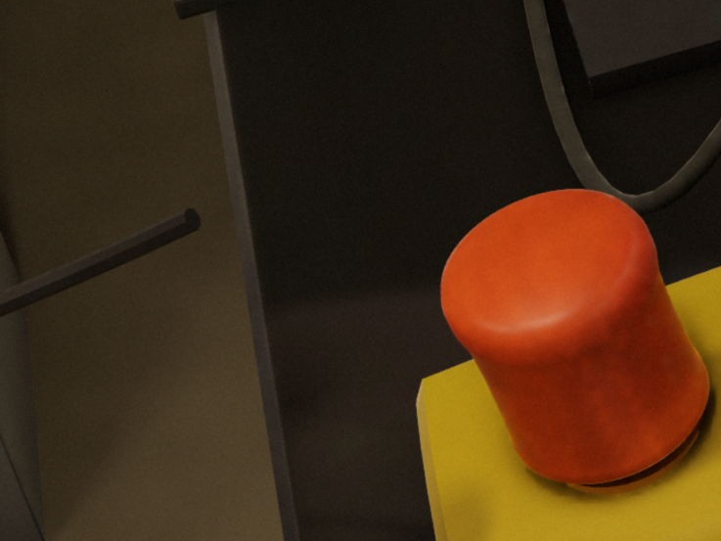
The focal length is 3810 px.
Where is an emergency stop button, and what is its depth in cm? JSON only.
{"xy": [563, 318], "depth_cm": 63.1}
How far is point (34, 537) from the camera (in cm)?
198.0
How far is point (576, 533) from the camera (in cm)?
65.4
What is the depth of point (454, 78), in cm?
85.8
